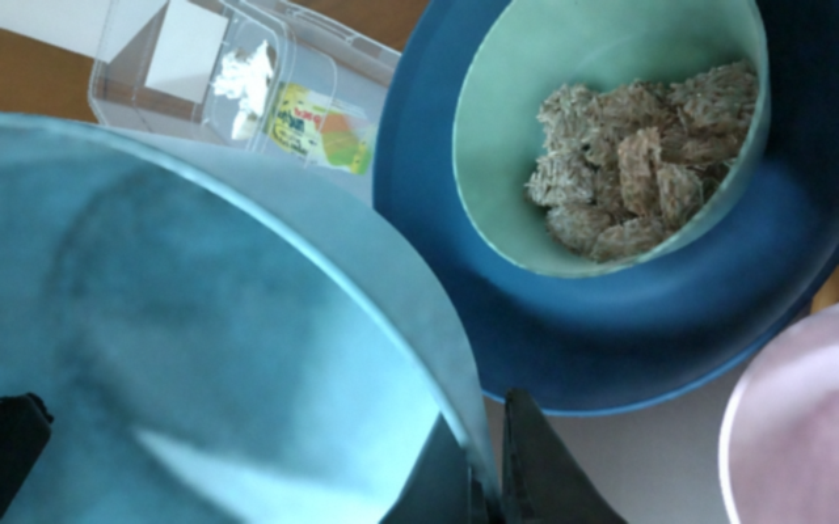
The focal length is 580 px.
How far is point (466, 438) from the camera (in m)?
0.06
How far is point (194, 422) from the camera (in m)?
0.14
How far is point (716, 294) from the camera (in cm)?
21.0
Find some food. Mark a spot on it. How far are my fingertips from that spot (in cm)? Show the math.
Where the fingertips would meet: at (482, 429), depth ≈ 9.7 cm
Food: at (561, 177), depth ≈ 24.5 cm
Forward = object depth - fingertip depth = 24.5 - 9.7 = 14.8 cm
Right of the fingertips ≈ 4.9 cm
Down from the fingertips ≈ -6.3 cm
Total distance = √(forward² + right² + down²) = √(14.8² + 4.9² + (-6.3)²) = 16.8 cm
